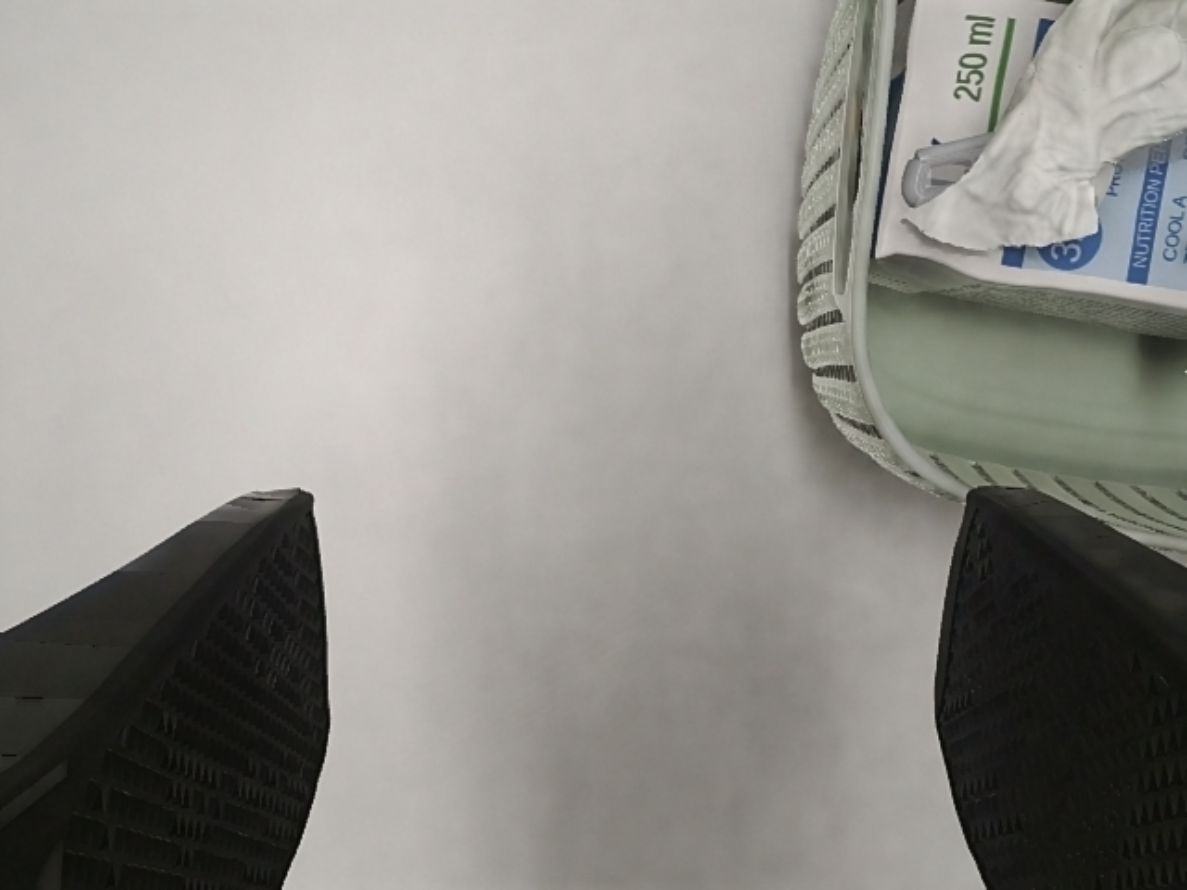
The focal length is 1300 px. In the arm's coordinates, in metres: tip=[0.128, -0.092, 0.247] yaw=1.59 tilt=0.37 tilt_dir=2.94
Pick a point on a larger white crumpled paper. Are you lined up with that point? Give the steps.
Larger white crumpled paper: at (1093, 102)
Spot straight below the gripper: (538, 460)
Offset right in the image: about 0.114 m
Offset up in the image: about 0.077 m
Image right, in the arm's axes = (cos(yaw), sin(yaw)) = (cos(1.59), sin(1.59)) = (-0.019, 1.000)
Image up, in the arm's axes = (-sin(yaw), cos(yaw)) = (-1.000, -0.019)
Move = offset right * image right + offset up * image up = 0.114 * (-0.019, 1.000) + 0.077 * (-1.000, -0.019) = (-0.079, 0.113) m
Goal = tip + move = (0.128, -0.092) + (-0.079, 0.113) = (0.049, 0.021) m
Distance to move = sqrt((-0.079)^2 + 0.113^2) = 0.138 m
Lined up (within 0.02 m)? 0.138 >= 0.02, so no
